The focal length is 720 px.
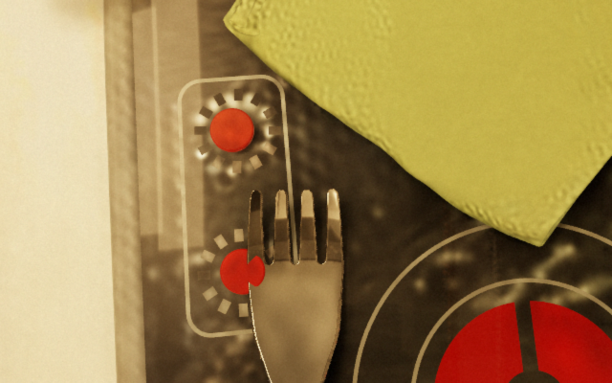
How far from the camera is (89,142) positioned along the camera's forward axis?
0.647 ft

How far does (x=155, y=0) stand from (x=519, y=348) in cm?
13.3

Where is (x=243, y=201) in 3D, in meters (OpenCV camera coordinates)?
(-0.016, 0.003, 0.190)

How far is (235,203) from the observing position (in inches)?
7.46

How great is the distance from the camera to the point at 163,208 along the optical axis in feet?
0.622

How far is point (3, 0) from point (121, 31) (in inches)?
1.46

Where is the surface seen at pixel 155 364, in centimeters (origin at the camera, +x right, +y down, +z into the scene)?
(-3.8, 4.3, 18.3)

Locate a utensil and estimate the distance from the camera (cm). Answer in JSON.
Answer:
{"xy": [292, 339], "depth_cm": 17.9}

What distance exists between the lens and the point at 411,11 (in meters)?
0.190

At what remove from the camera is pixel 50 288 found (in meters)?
0.190

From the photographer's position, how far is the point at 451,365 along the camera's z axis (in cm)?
18.2

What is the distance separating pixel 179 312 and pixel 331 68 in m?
0.074

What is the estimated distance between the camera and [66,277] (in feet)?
0.626

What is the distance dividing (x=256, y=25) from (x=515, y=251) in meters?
0.090

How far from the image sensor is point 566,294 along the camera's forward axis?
0.185 metres
